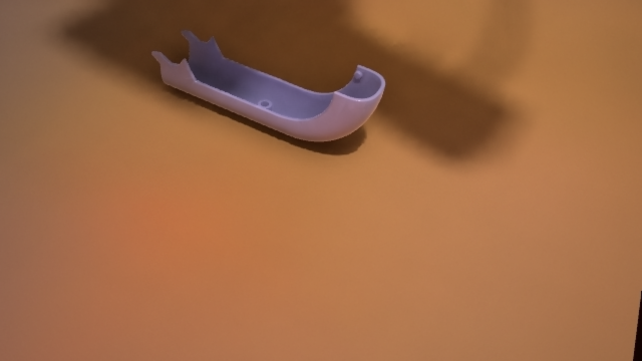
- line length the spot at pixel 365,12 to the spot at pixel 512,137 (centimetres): 8.6
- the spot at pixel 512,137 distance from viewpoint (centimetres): 22.0
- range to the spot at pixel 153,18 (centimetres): 25.2
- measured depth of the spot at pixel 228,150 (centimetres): 20.2
